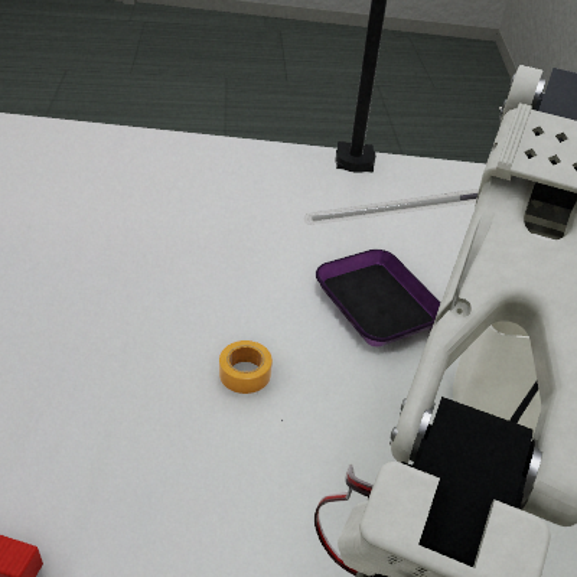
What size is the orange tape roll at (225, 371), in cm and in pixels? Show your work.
True size: about 4.4 cm
Edge pixels: (245, 340), (245, 393)
Apparent size = 393 - 340 = 53 px
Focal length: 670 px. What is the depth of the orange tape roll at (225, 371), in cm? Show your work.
Distance from the camera = focal length * true size / apparent size = 670 * 4.4 / 53 = 55.6 cm
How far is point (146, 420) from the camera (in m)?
0.499
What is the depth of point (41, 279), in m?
0.604
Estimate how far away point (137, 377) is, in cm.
52.9
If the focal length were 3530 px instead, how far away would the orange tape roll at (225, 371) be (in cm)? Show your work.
Distance from the camera = focal length * true size / apparent size = 3530 * 4.4 / 53 = 293.1 cm
